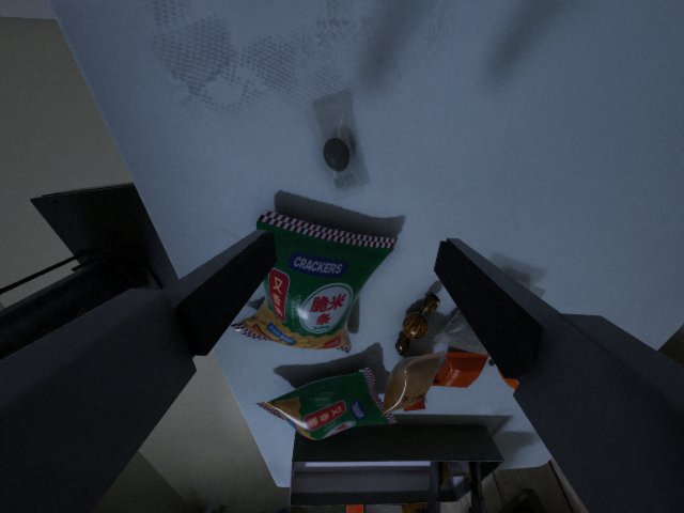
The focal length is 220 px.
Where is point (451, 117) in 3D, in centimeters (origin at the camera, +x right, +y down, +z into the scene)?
(7.1, -9.1, 14.0)

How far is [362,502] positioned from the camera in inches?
14.25

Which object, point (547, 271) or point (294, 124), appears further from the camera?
point (547, 271)

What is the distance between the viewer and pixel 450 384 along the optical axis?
0.249 metres

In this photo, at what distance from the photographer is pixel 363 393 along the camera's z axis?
236 mm

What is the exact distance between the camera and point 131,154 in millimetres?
141

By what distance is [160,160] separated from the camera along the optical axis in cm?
14.4

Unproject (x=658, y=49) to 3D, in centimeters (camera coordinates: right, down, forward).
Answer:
(18.9, -12.4, 12.9)

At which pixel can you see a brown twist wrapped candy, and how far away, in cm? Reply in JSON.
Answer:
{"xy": [415, 320], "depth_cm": 20.1}

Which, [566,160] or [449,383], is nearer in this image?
[566,160]

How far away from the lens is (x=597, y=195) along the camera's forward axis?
170 mm

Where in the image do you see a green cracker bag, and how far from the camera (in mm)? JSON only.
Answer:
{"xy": [307, 269], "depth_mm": 149}

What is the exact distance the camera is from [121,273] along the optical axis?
2.129 feet

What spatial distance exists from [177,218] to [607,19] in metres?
0.295

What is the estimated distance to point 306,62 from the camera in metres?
0.124

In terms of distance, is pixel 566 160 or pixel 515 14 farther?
pixel 566 160

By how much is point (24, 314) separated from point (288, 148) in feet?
2.348

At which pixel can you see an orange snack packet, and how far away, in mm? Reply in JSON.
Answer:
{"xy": [467, 363], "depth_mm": 239}

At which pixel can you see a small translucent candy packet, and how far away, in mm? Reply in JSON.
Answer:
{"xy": [342, 162], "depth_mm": 136}

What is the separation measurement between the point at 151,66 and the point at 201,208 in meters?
0.081

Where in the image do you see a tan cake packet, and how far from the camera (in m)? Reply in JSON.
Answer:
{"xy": [413, 382], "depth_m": 0.198}

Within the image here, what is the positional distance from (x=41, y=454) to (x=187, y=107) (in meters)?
0.167
